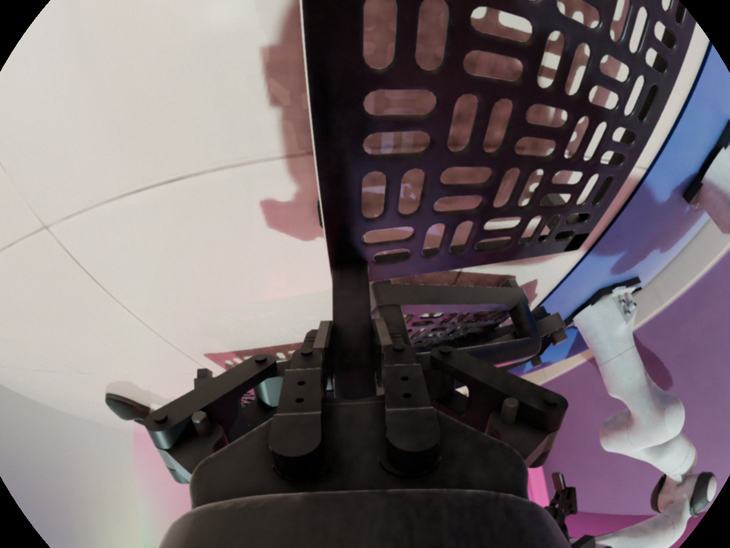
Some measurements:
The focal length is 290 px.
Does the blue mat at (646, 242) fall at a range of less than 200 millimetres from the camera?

No.

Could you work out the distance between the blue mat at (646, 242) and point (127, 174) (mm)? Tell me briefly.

About 739 millimetres apart.

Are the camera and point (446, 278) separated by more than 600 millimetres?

No.

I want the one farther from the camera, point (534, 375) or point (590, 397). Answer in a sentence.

Point (534, 375) is the farther one.

